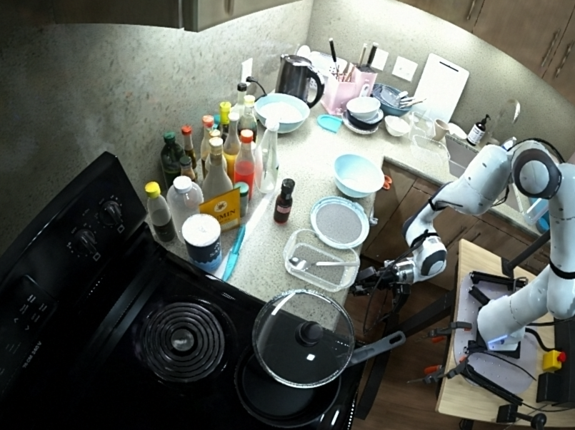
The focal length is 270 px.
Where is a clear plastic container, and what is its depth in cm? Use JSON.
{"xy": [298, 243], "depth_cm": 75.9}
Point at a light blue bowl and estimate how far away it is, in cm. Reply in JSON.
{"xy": [358, 184], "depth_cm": 94.5}
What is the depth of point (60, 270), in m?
0.355
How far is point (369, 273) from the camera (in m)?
0.725
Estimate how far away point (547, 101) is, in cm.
94.2
